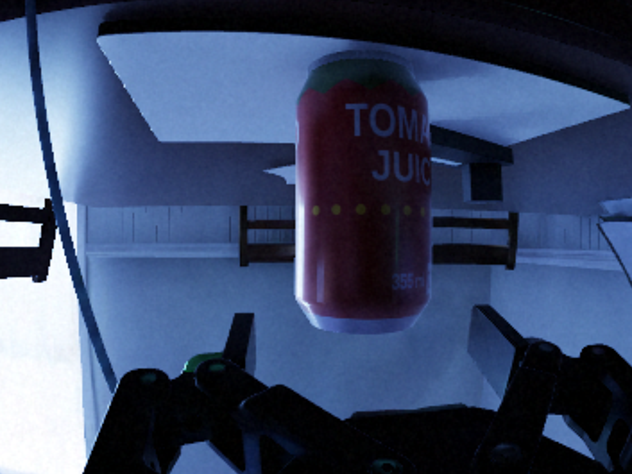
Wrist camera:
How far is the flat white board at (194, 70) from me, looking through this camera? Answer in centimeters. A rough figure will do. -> 19 cm
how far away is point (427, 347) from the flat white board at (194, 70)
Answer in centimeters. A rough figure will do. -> 181 cm
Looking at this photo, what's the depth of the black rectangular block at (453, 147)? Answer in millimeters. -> 308 mm
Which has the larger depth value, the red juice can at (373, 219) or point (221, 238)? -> Point (221, 238)
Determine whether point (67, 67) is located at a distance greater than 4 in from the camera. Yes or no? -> Yes
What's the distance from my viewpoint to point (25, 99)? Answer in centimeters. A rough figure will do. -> 22 cm
